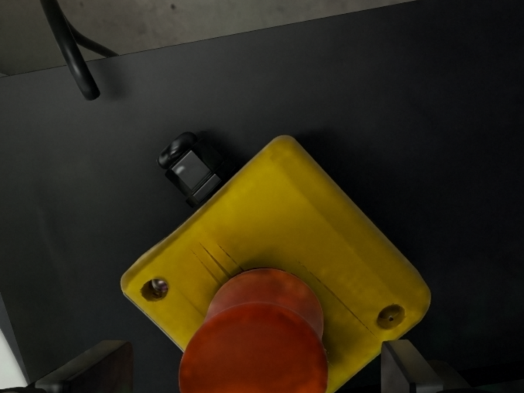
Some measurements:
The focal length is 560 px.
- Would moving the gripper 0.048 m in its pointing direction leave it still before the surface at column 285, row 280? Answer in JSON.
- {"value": false}
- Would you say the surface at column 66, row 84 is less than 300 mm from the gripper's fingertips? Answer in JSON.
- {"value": true}
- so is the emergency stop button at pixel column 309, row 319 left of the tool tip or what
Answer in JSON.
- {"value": false}
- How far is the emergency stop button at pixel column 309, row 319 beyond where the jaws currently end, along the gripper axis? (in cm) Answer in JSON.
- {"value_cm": 0.8}
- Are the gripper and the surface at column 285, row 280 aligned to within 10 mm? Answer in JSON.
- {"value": false}
